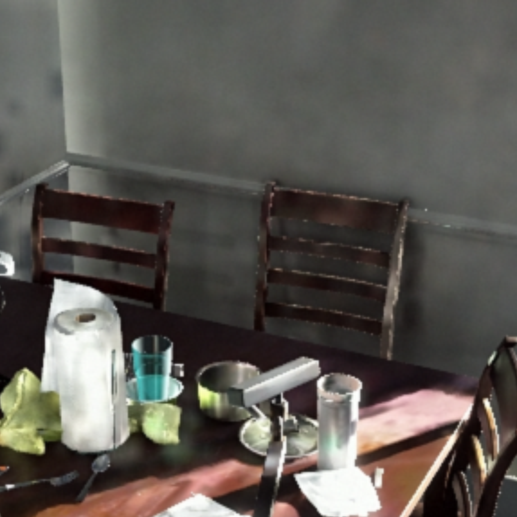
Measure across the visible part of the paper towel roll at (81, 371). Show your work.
Physical size ≈ 37.3 cm
Endpoints: (75, 283), (87, 452)
Size in pixels = √((87 - 75)² + (452 - 283)²) = 169 px
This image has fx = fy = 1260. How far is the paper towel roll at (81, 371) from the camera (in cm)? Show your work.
Distance = focal length · physical size / size in pixels = 1260 · 37.3 / 169 = 278.1 cm
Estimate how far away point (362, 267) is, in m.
3.616
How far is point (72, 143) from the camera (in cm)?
389.9
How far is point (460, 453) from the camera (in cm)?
283.7
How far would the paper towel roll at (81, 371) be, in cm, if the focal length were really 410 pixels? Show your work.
Distance = focal length · physical size / size in pixels = 410 · 37.3 / 169 = 90.5 cm
